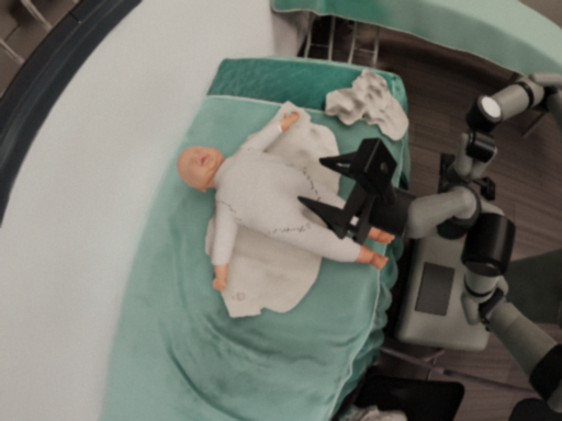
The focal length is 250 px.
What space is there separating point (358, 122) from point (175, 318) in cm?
66.2

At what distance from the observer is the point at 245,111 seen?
0.666 metres

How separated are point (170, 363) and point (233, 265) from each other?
0.293 metres

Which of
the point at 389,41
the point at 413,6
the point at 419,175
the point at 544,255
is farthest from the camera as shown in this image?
the point at 389,41

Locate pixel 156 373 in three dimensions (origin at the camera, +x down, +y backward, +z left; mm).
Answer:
(403, -482, 308)

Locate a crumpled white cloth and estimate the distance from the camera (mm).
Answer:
[377, 94], 591 mm

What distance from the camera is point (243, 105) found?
672mm

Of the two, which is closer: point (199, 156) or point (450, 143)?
point (199, 156)

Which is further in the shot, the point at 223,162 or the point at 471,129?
the point at 223,162

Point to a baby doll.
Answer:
[257,182]

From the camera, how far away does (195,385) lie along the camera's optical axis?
1.520 ft

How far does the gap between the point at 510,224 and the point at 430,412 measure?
75.7 centimetres

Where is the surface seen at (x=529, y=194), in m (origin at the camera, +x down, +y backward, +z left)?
(-0.100, -1.038, -1.556)

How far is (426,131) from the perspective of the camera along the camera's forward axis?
1.264m

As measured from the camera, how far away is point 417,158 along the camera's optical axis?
1.224 metres

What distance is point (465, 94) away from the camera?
1.303 m

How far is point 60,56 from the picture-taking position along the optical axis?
29.1cm

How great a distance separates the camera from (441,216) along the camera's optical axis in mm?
236

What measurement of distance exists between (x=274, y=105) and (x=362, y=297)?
53.5 centimetres

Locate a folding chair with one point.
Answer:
(441, 407)
